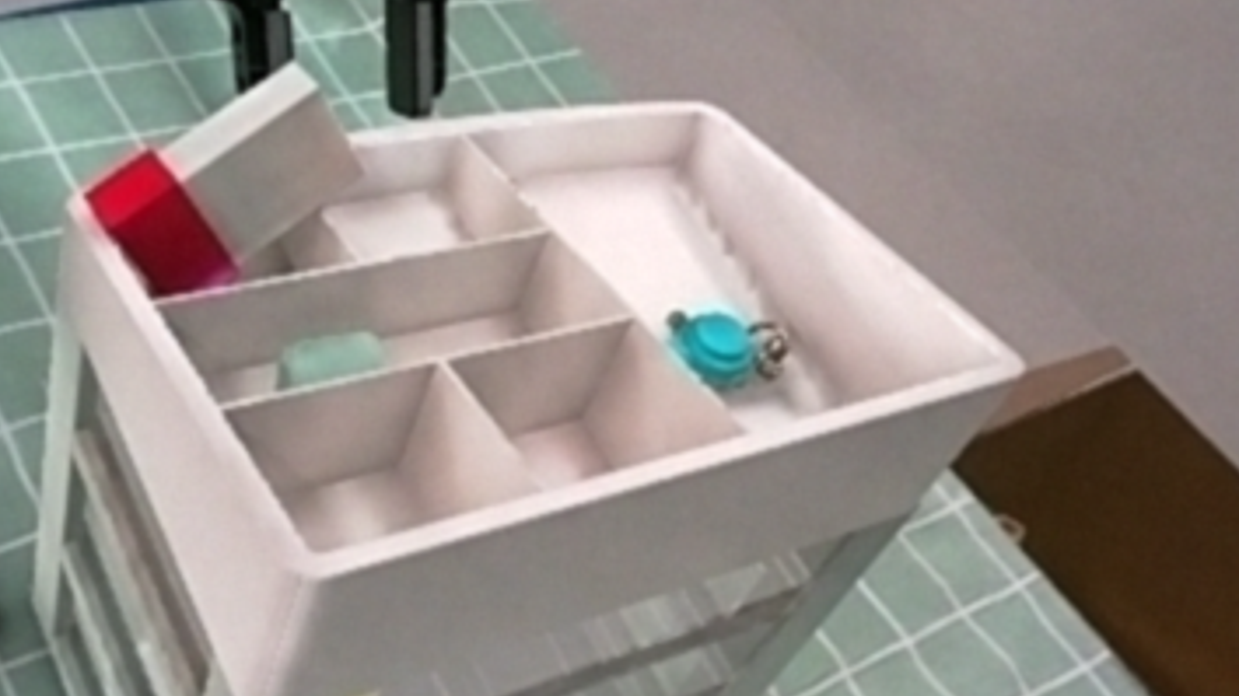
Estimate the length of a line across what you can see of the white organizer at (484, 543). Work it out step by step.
True span ≈ 31.4 cm
Opposite edges: (38, 619), (937, 287)
Span in the image = √((937 − 38)² + (619 − 287)²) = 958 px
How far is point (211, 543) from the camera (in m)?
0.348
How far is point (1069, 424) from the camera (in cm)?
136.3
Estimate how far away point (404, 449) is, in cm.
39.9
